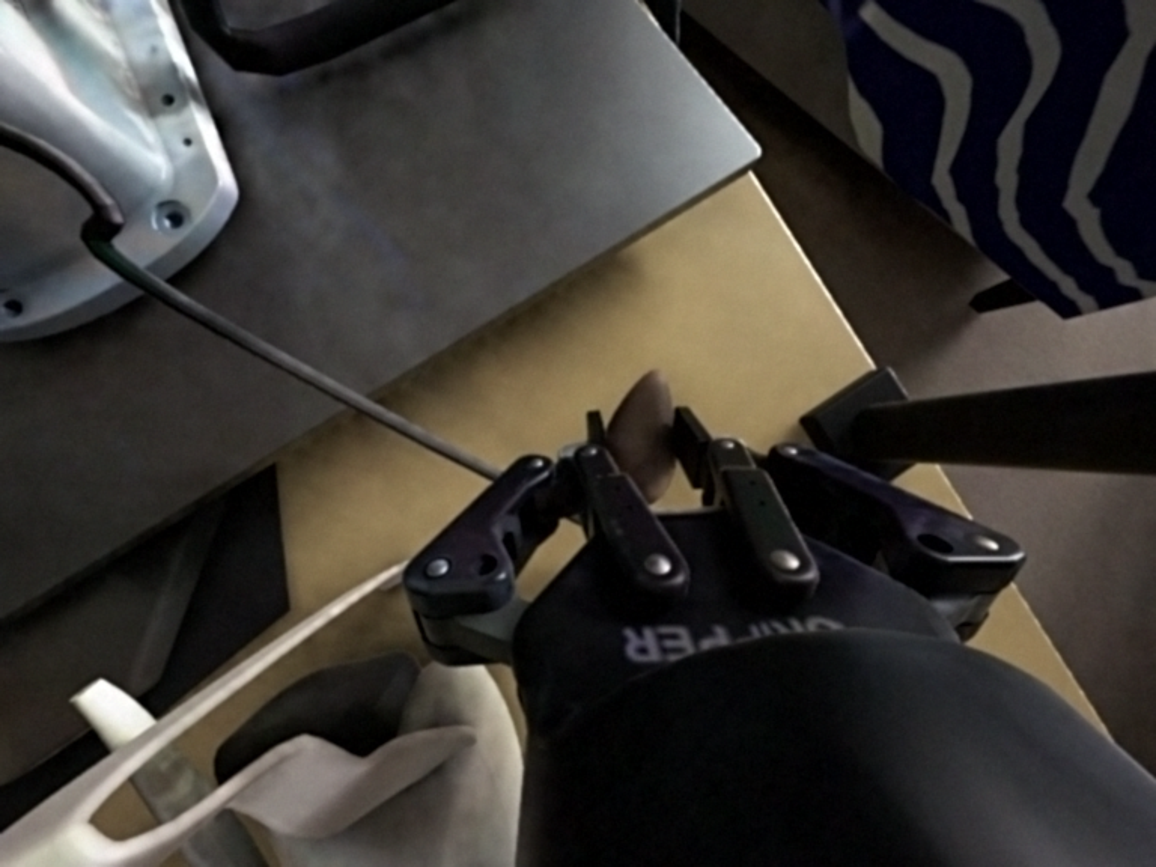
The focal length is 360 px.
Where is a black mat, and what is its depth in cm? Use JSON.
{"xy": [235, 583], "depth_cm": 20.8}
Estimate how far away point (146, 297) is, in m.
0.18
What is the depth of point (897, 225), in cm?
102.1
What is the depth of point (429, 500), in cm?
21.6
